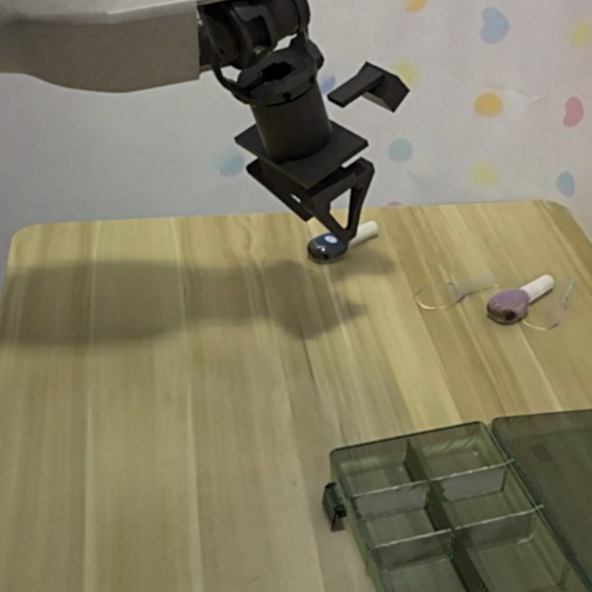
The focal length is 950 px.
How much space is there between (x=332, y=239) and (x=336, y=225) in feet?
0.580

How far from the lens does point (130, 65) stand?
2.267ft

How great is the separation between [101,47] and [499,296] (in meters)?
0.435

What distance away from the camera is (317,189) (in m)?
0.766

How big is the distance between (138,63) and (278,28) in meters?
0.102

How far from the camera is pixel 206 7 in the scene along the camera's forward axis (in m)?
0.691

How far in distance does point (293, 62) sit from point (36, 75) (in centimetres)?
18.8

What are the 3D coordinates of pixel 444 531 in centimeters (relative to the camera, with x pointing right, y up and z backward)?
(10.3, -16.3, -64.7)

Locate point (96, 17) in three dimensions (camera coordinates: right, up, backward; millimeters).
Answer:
(-128, 181, -642)

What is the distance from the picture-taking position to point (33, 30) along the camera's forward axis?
0.653 m

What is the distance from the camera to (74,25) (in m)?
0.645

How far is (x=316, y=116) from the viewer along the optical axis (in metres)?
0.752

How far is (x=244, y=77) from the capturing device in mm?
749

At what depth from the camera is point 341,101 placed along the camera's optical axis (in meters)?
0.784
